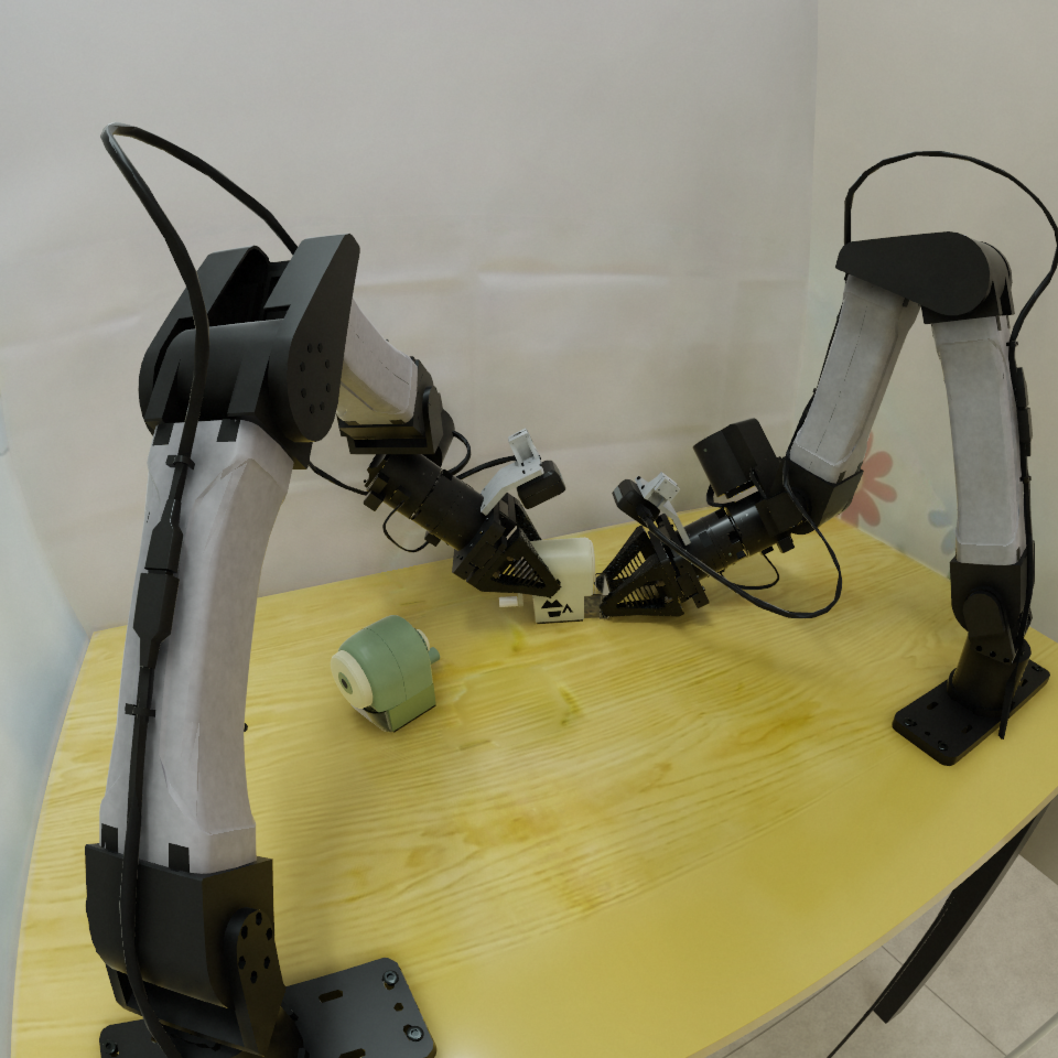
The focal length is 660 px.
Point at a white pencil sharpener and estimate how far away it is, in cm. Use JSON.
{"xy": [565, 565], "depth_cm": 63.0}
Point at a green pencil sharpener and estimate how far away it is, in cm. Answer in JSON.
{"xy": [393, 659], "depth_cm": 48.0}
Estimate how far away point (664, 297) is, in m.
0.777
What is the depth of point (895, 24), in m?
0.613
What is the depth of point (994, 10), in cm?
49.4
